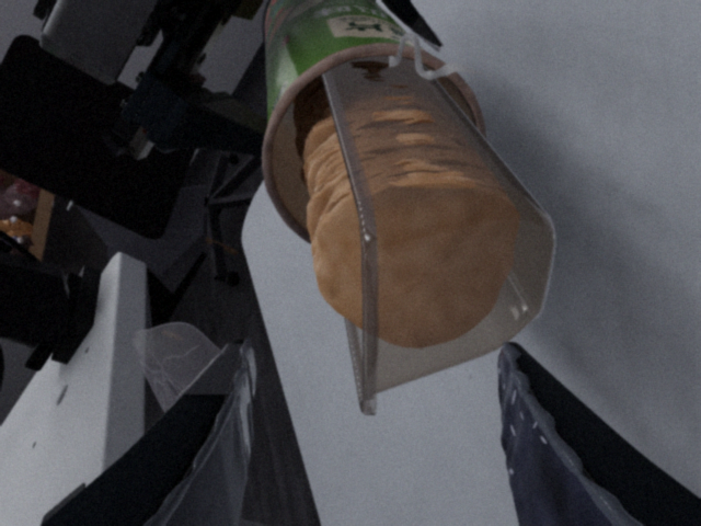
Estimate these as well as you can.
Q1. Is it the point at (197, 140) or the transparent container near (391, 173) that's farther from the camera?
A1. The point at (197, 140)

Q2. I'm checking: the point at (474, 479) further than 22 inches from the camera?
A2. No

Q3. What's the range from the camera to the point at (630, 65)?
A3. 10.1 inches

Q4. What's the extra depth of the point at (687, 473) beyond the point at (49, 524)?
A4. 4.7 inches

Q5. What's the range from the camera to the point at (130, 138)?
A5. 10.8 inches

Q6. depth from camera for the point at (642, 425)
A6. 7.6 inches

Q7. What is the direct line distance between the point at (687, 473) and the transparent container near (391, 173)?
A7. 5.1 inches

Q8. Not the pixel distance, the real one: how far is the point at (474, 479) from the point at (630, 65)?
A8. 7.3 inches

